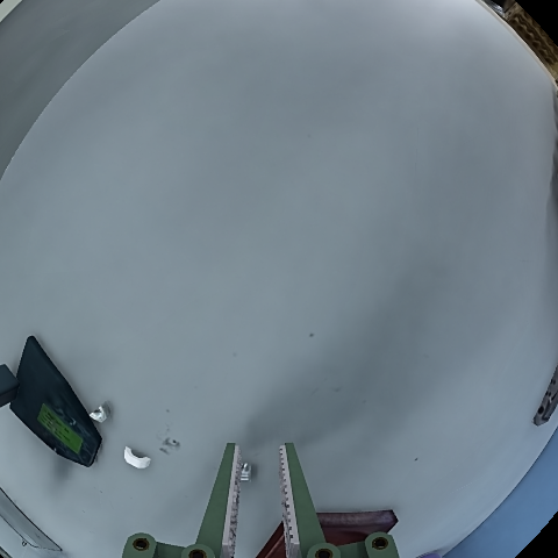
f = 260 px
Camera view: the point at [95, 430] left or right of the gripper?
left

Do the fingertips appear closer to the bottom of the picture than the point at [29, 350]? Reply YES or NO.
YES

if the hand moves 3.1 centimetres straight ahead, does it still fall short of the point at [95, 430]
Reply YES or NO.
NO

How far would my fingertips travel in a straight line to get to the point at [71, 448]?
roughly 15.2 centimetres

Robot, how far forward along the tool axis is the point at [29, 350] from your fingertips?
roughly 1.3 centimetres

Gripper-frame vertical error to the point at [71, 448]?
3.0 centimetres down

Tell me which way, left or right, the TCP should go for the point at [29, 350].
left

